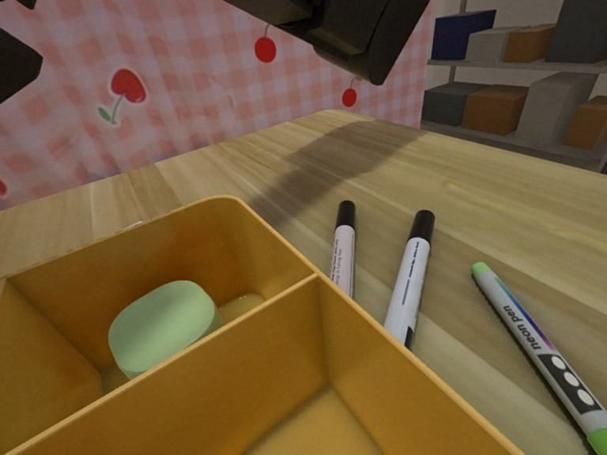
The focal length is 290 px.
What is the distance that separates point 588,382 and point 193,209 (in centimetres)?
21.5

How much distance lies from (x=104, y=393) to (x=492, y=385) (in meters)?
0.203

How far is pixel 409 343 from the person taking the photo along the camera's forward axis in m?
0.153

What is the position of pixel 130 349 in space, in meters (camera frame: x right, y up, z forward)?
(-0.068, -0.048, 0.114)

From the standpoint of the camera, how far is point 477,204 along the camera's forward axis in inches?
10.45

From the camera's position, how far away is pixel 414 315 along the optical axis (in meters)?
0.166

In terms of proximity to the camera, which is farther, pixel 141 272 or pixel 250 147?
pixel 250 147

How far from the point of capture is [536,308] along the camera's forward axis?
0.573 ft

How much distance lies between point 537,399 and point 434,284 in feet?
0.252

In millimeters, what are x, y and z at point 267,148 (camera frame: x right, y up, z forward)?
(-55, 120, 445)

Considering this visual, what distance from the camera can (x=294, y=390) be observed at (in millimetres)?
133

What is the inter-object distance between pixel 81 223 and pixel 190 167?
0.500 feet

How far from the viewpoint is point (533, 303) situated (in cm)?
17.7

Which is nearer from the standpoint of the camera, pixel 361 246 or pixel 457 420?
pixel 457 420

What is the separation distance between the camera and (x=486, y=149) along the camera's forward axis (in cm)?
35.4

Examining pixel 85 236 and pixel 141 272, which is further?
pixel 85 236

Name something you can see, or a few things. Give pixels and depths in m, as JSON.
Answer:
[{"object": "green capped white marker", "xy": [525, 325], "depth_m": 0.153}]

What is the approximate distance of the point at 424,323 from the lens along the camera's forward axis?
0.575ft
